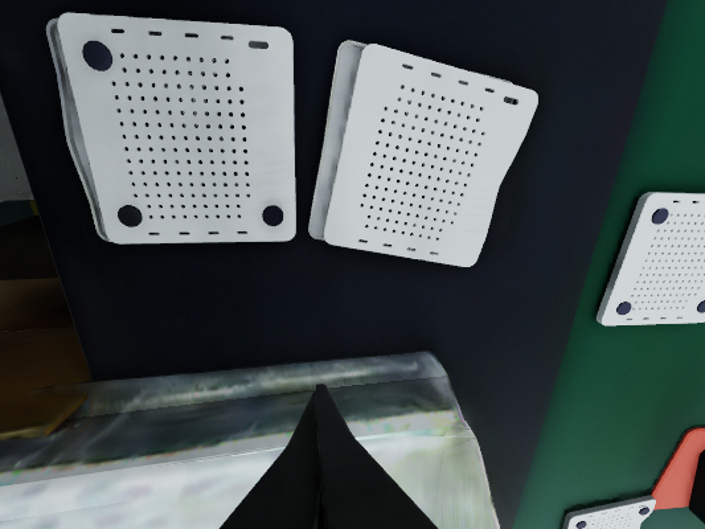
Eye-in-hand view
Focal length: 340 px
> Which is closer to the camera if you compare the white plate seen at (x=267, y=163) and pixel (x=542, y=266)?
white plate seen at (x=267, y=163)
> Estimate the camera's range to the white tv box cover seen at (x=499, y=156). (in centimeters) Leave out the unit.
19.8
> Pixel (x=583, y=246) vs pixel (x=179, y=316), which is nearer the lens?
pixel (x=179, y=316)
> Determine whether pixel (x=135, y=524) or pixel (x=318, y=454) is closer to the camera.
pixel (x=318, y=454)
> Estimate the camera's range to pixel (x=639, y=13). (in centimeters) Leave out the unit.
19.5
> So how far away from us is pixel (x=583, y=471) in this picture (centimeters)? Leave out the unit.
35.9
